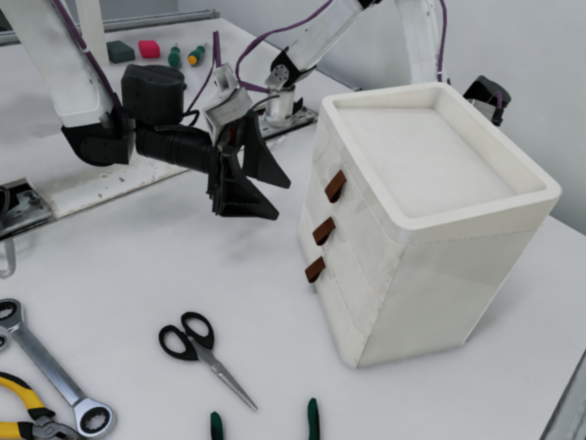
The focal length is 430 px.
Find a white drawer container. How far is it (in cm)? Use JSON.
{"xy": [399, 227], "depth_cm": 41.2}
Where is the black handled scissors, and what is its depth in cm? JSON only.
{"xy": [201, 349], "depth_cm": 55.0}
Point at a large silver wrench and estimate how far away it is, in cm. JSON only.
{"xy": [69, 388], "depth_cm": 48.4}
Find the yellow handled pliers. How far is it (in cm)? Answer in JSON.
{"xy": [42, 416], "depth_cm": 45.7}
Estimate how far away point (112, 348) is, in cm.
53.8
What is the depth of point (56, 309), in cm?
56.5
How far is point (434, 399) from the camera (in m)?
0.56
